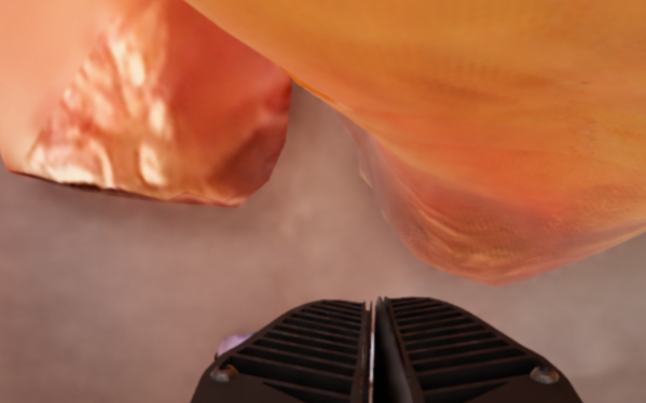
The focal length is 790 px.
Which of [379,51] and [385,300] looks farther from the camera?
[385,300]

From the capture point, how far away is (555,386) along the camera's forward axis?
4.28 inches

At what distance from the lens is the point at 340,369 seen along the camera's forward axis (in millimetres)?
117

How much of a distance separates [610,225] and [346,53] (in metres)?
0.258

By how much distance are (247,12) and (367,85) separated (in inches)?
1.47

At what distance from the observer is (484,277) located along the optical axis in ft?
1.490

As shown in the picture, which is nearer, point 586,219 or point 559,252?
point 586,219

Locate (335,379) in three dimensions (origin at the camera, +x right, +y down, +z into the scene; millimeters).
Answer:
(2, 26, 113)

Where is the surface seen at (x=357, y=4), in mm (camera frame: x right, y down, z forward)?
(3, -17, 68)

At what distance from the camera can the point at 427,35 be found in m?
0.079

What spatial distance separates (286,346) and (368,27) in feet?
0.210

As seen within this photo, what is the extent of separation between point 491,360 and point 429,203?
0.210m

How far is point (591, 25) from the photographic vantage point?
0.076m

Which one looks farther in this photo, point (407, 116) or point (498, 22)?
point (407, 116)

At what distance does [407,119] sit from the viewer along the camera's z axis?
14.3cm

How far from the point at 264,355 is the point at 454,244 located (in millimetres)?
265

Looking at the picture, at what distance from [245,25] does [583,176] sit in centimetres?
15.2

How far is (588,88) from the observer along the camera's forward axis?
11.0cm

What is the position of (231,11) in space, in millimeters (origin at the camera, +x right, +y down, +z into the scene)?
(-9, -20, 81)

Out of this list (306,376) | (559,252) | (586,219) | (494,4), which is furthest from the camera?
(559,252)

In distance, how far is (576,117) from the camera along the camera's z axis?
0.141 meters

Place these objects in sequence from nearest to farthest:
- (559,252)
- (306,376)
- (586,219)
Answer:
(306,376) < (586,219) < (559,252)

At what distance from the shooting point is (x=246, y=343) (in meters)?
0.125
